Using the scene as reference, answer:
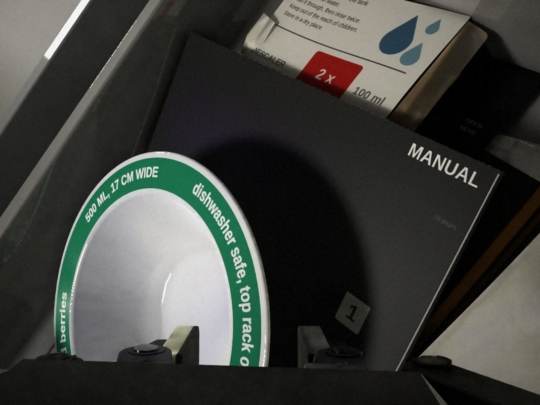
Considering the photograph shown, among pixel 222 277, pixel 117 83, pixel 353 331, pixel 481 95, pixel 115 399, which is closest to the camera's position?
pixel 115 399

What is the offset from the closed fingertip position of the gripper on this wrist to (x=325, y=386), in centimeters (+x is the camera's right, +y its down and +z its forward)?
(1.1, -3.4, -13.3)

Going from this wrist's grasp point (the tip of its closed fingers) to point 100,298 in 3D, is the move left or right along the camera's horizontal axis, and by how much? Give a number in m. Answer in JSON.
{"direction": "left", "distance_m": 0.091}

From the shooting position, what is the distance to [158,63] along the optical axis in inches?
14.34

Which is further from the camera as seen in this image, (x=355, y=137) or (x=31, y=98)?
(x=31, y=98)

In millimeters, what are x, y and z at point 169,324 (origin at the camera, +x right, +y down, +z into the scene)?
(-58, 70, 340)

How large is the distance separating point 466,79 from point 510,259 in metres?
0.093

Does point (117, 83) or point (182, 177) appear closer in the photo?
point (182, 177)

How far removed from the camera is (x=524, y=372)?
0.758ft

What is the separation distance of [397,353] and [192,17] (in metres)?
0.234

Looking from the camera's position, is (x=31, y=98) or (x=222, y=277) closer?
(x=222, y=277)

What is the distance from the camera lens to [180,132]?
1.164 ft

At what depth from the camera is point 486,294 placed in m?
0.248

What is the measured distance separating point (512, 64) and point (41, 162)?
0.269 m

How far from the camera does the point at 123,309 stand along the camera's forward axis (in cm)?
34.3

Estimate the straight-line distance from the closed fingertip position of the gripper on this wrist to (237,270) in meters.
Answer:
0.074

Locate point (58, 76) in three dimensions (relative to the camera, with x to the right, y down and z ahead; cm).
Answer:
(-14.5, -8.7, 40.3)

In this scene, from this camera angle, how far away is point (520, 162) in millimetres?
269

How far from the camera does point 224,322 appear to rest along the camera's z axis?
0.311 metres

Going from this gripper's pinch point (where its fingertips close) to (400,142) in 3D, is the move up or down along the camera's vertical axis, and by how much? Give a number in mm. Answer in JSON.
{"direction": "up", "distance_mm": 74}

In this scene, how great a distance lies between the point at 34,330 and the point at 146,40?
205mm

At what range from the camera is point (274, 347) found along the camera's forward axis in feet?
0.963

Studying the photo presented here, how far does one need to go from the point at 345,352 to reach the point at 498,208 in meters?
0.163

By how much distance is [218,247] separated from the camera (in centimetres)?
25.8

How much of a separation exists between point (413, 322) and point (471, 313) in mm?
25

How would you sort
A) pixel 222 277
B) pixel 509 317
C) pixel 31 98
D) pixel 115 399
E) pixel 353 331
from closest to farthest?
pixel 115 399, pixel 509 317, pixel 353 331, pixel 222 277, pixel 31 98

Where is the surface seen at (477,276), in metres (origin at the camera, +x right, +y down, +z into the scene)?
(0.091, 0.032, 0.261)
